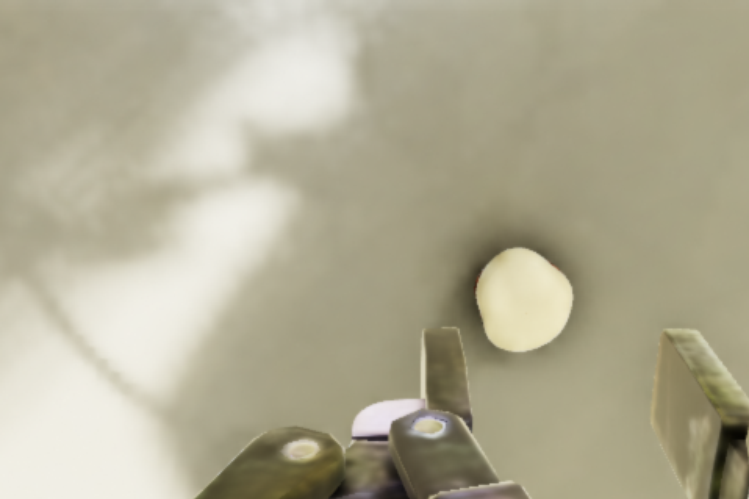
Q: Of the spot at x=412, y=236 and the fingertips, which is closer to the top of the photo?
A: The spot at x=412, y=236 is closer to the top edge than the fingertips.
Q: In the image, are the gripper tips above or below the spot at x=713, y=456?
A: The gripper tips appear above the spot at x=713, y=456 in the image.
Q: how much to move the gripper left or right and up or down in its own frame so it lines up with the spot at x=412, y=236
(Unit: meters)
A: Aligning the claw with the spot at x=412, y=236 in the end effector's frame takes 0.029 m to the left and 0.016 m up.
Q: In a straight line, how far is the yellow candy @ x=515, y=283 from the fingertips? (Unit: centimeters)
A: I estimate 3.2 cm.
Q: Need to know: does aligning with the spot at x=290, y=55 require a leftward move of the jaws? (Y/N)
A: Y
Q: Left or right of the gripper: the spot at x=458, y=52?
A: Left, I think.
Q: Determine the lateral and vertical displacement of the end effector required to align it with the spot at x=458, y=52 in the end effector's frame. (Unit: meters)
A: Shift 0.018 m to the left and 0.059 m up.
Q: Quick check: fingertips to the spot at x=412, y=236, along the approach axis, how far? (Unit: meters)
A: It's 0.042 m.
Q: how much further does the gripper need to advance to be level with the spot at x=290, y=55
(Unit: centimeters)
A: Roughly 4.2 cm.
